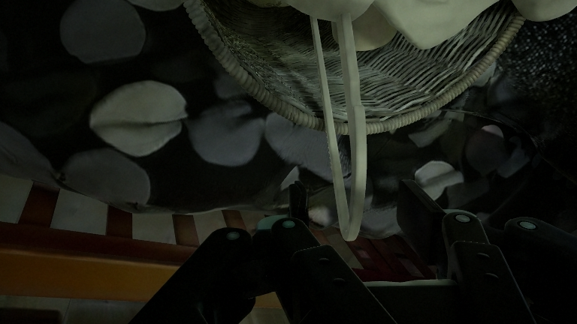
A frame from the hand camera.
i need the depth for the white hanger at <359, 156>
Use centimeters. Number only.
15.0

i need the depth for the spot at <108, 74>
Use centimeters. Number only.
43.9

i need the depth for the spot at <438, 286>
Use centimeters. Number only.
9.4

